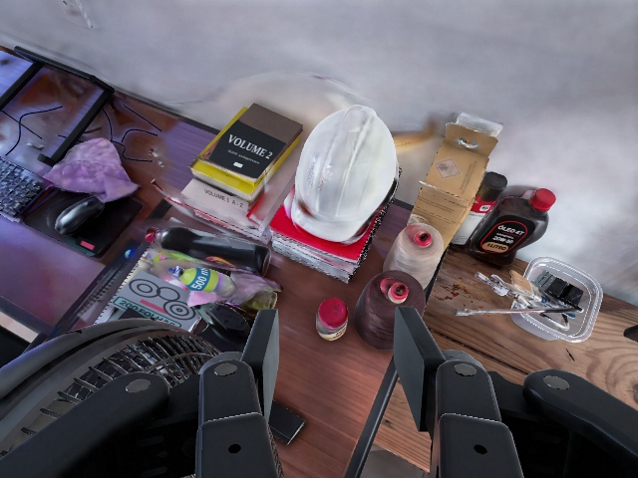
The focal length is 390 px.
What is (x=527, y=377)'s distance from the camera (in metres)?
0.09

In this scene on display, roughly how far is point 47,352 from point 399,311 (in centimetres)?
22.3

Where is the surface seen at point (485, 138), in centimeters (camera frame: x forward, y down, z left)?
(75.4, -19.6, -32.6)

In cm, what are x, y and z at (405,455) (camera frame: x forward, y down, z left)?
(78.8, 44.3, -17.6)

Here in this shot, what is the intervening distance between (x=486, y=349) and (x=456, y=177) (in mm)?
419

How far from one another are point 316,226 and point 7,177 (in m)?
0.85

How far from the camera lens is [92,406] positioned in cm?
7.9

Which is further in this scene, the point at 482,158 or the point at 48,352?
the point at 482,158

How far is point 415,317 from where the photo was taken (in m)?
0.12

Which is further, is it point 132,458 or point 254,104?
point 254,104

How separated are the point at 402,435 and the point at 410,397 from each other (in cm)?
79.6

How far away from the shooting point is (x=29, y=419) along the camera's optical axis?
19.4 cm

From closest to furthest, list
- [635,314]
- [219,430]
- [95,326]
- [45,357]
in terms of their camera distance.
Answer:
[219,430] → [45,357] → [95,326] → [635,314]

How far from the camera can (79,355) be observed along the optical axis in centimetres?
24.4

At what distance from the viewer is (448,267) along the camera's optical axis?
1.00 metres

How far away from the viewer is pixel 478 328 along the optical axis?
3.032 ft

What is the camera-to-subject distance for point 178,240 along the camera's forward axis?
0.86 meters
